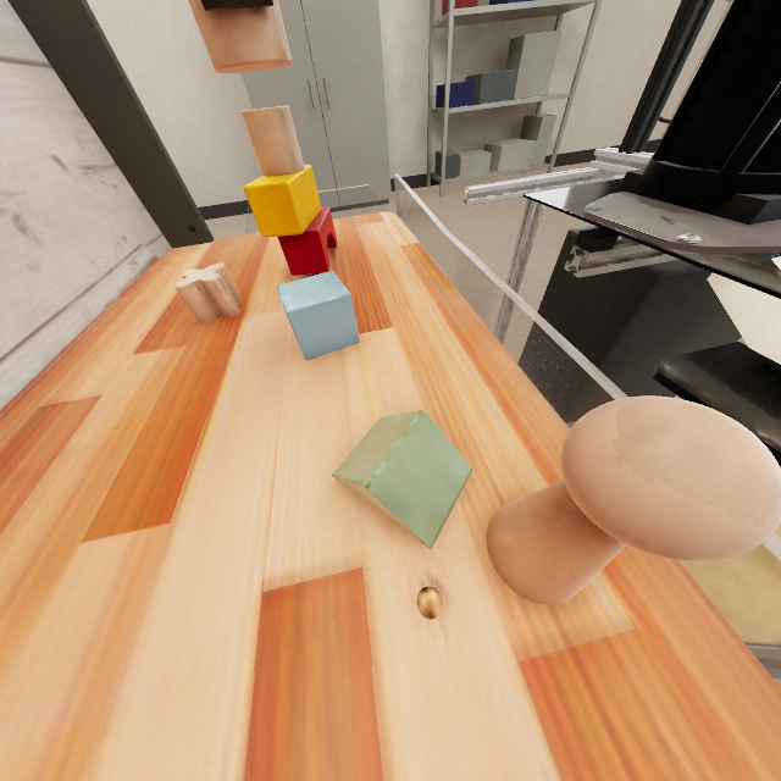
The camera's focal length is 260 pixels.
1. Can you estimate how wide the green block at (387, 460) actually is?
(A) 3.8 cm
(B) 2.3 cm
(A) 3.8 cm
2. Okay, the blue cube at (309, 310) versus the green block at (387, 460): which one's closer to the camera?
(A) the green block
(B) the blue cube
(A) the green block
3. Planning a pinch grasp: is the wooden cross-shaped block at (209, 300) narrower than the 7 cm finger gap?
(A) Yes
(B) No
(A) Yes
